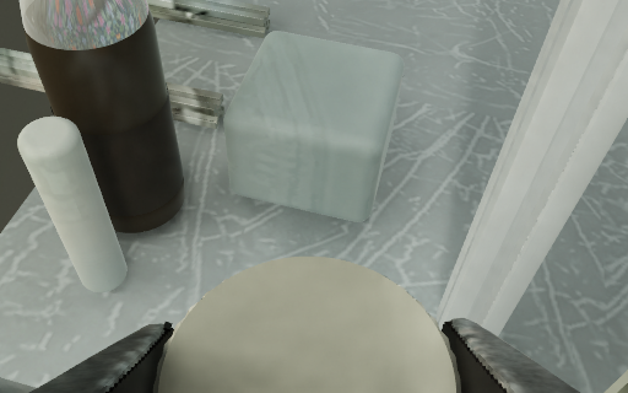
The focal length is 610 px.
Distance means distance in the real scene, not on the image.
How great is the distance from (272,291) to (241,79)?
0.436 meters

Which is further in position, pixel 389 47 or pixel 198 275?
pixel 389 47

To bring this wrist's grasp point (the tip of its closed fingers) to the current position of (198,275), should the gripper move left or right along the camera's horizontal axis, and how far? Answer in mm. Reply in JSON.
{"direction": "left", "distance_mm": 72}

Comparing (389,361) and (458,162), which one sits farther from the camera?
(458,162)

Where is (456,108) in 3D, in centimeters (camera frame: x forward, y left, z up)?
(49.0, -11.6, 7.1)

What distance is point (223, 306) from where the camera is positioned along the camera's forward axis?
0.271 feet

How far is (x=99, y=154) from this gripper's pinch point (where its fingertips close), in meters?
0.272

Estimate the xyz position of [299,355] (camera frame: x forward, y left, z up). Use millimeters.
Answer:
(78, 2, -20)

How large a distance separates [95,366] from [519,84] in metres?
0.501

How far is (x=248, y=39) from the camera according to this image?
537 millimetres

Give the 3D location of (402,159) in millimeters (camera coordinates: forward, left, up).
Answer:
(451, -66, 28)

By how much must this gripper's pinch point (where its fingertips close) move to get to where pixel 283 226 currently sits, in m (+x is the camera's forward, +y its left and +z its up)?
(0.316, 0.019, 0.004)

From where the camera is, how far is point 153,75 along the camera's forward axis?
0.318 meters

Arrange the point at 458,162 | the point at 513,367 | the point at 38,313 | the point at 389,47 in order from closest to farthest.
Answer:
1. the point at 513,367
2. the point at 38,313
3. the point at 458,162
4. the point at 389,47

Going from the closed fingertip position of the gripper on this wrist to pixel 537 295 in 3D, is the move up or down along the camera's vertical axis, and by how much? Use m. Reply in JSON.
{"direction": "down", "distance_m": 0.038}

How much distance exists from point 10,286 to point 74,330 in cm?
5.4

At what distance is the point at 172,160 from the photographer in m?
0.369

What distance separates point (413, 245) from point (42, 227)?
0.804ft

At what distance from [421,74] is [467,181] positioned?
0.400ft

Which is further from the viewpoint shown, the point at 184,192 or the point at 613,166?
the point at 613,166

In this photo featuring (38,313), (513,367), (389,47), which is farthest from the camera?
(389,47)

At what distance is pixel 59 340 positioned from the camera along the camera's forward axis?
0.348 metres

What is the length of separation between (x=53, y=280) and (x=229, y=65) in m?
0.232

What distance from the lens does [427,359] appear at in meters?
0.078

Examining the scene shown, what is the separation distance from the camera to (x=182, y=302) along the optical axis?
1.203 feet

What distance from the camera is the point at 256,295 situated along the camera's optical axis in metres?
0.084

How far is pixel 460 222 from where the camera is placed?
41.5 cm
